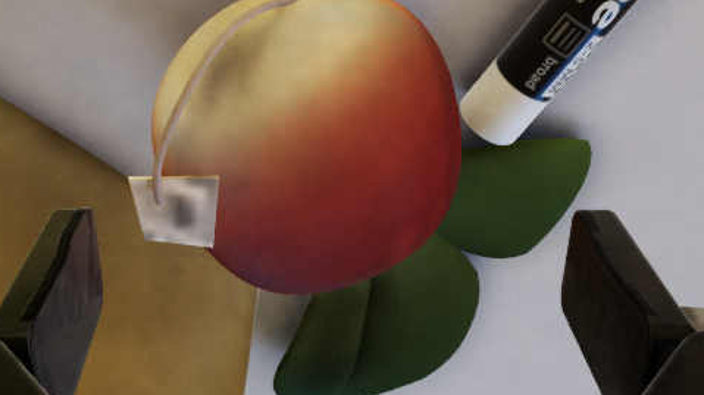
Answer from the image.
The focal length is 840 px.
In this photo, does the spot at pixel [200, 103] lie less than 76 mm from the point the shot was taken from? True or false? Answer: false
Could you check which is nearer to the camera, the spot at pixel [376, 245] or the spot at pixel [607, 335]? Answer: spot at pixel [607, 335]
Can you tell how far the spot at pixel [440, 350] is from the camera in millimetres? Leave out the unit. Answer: 309
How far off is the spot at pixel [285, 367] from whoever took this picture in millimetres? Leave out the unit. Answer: 298
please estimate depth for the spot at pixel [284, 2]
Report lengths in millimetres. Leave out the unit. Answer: 176
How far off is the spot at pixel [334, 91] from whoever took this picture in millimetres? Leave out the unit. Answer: 175
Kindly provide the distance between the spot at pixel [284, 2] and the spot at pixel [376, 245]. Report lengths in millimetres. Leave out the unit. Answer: 59
